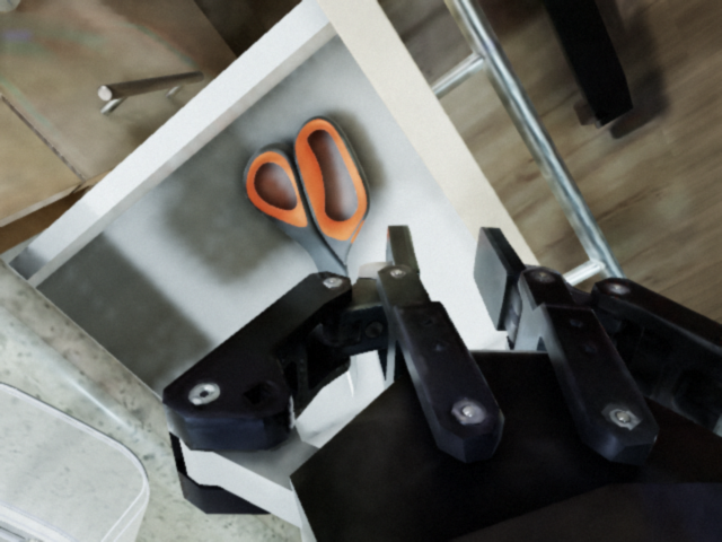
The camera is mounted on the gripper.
Q1. In this picture, how far from the camera is pixel (445, 246)? Tell me briefly.
A1. Looks like 307 millimeters.

Q2. In this picture, how far from the camera is pixel (498, 53)? Tell me briefly.
A2. Looks like 210 millimeters.

Q3. In this picture, how far from the camera is the orange handled scissors at (318, 237)? Tell me briefly.
A3. Looks like 294 millimeters.

Q4. In this picture, how far from the camera is pixel (267, 44)? Tell me briefly.
A4. Looks like 188 millimeters.

Q5. In this picture, how far from the camera is pixel (291, 85)? Tell me briefly.
A5. Looks like 266 millimeters.

Q6. In this picture, how far from the camera is pixel (169, 2)? Tell me briefly.
A6. Looks like 688 millimeters.

Q7. Pixel (226, 232) or pixel (360, 405), which one's closer? Tell me briefly.
A7. Pretty sure it's pixel (226, 232).

Q8. How far is the orange handled scissors at (318, 237) away from pixel (360, 405)? Tell me briefly.
A8. Roughly 155 millimeters in a straight line.

